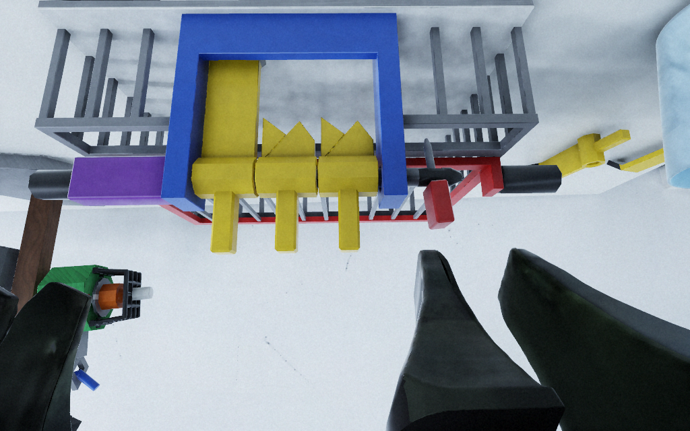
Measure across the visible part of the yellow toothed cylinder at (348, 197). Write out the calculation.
Real span ≈ 5.6 cm
Endpoints: (348, 130), (348, 252)
Span in pixels = 252 − 130 = 122 px
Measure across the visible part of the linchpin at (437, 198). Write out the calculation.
Real span ≈ 2.2 cm
Endpoints: (434, 180), (442, 228)
Span in pixels = √((442 − 434)² + (228 − 180)²) = 49 px
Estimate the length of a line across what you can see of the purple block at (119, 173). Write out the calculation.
Real span ≈ 2.2 cm
Endpoints: (119, 156), (119, 205)
Span in pixels = 205 − 156 = 49 px
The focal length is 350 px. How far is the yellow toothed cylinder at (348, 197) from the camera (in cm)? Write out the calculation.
Distance = focal length × real span / span in pixels = 350 × 5.6 / 122 = 16.1 cm
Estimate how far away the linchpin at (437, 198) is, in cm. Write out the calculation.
Distance = focal length × real span / span in pixels = 350 × 2.2 / 49 = 15.7 cm
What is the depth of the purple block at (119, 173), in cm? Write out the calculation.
Distance = focal length × real span / span in pixels = 350 × 2.2 / 49 = 15.7 cm
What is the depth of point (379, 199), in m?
0.164
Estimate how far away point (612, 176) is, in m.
0.424
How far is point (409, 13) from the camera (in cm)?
16.8
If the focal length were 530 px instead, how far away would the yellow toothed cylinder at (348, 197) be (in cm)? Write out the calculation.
Distance = focal length × real span / span in pixels = 530 × 5.6 / 122 = 24.3 cm
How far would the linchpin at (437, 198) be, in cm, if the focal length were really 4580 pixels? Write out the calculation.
Distance = focal length × real span / span in pixels = 4580 × 2.2 / 49 = 205.6 cm
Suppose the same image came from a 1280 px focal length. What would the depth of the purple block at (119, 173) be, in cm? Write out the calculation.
Distance = focal length × real span / span in pixels = 1280 × 2.2 / 49 = 57.5 cm
